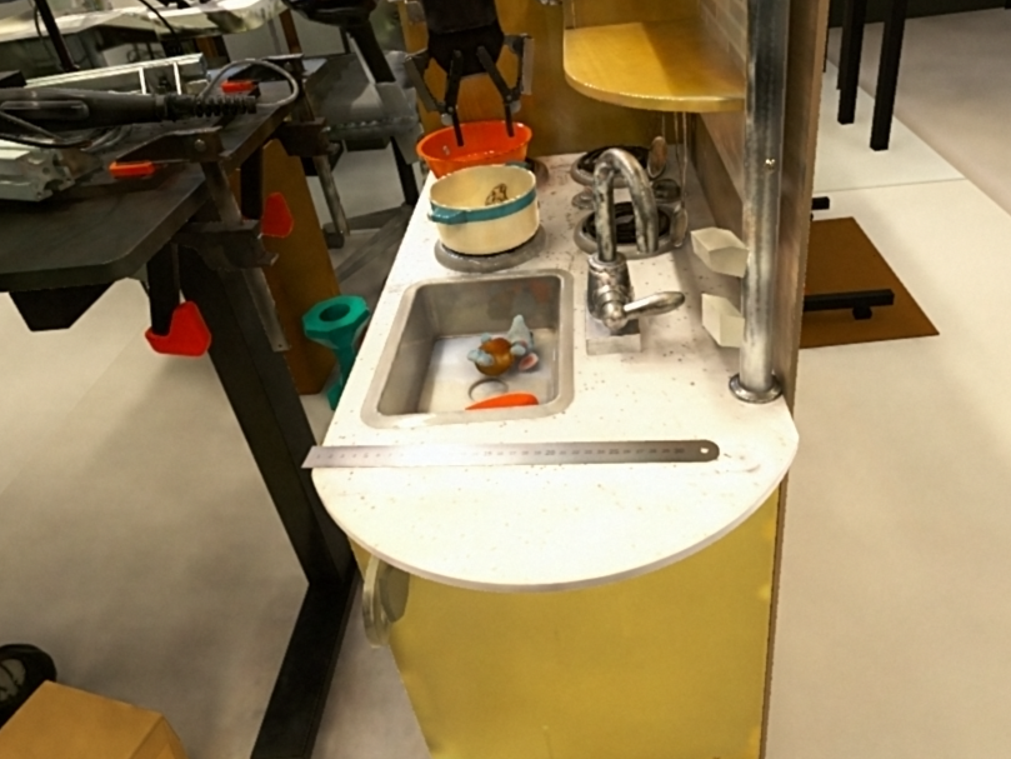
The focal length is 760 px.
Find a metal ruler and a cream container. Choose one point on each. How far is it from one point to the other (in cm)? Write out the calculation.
Metal ruler: pixel (433, 457), depth ≈ 60.5 cm
Cream container: pixel (455, 194), depth ≈ 91.5 cm
Gap across the image ≈ 26.1 cm
Depth gap = 91.5 - 60.5 = 31.0 cm
Total distance = sqrt(gap across the image^2 + depth gap^2) = sqrt(26.1^2 + 31.0^2) = 40.5 cm
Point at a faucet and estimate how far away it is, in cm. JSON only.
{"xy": [637, 176], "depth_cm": 58.9}
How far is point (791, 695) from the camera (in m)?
1.00
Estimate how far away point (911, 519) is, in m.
1.22
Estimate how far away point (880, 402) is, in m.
1.46
